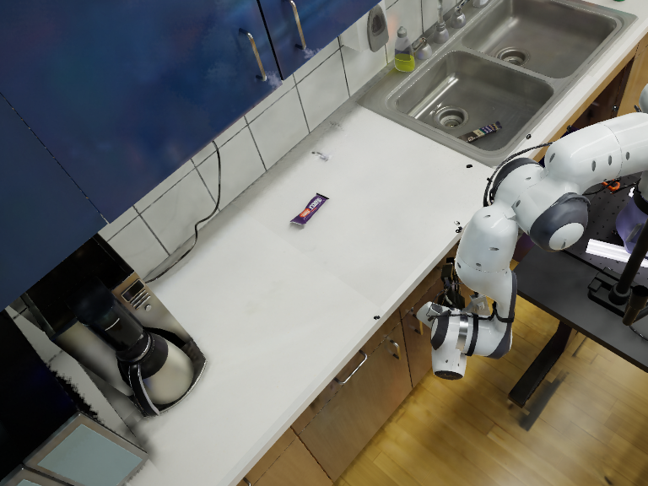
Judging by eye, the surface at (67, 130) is 84 centimeters from the camera.
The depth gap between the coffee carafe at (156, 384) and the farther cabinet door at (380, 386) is 47 centimeters.
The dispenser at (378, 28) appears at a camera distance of 166 centimeters.
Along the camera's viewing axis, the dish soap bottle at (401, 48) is 186 centimeters out.
